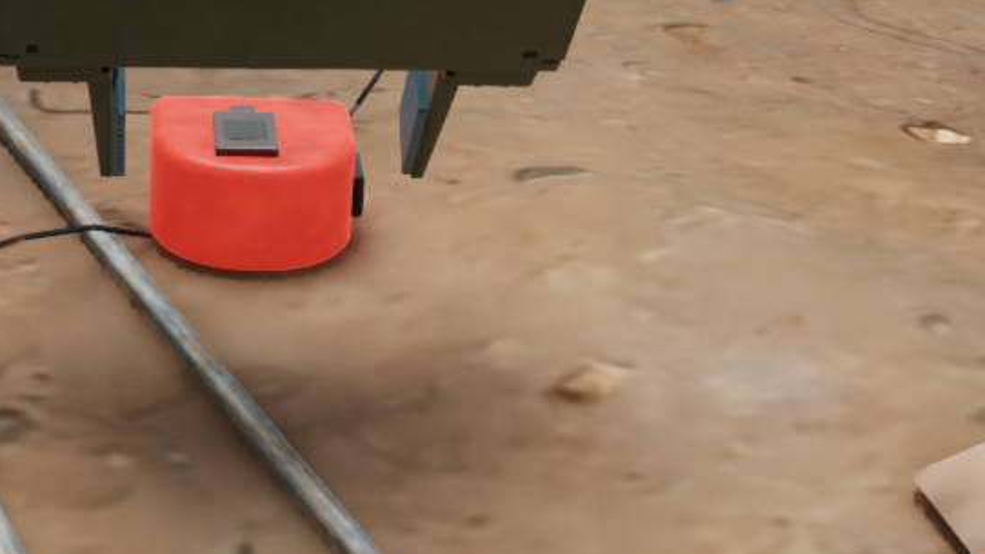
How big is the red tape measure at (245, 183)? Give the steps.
Physical size ≈ 6.9 cm
Endpoints: (149, 183), (365, 183)
Size in pixels = 365 - 149 = 216 px
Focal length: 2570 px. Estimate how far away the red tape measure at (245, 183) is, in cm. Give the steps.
Depth = focal length · physical size / size in pixels = 2570 · 6.9 / 216 = 82.1 cm
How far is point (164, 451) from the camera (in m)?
0.70
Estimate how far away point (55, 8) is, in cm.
66.1
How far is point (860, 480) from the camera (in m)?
0.71
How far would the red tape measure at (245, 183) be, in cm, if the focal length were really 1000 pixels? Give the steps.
Depth = focal length · physical size / size in pixels = 1000 · 6.9 / 216 = 31.9 cm
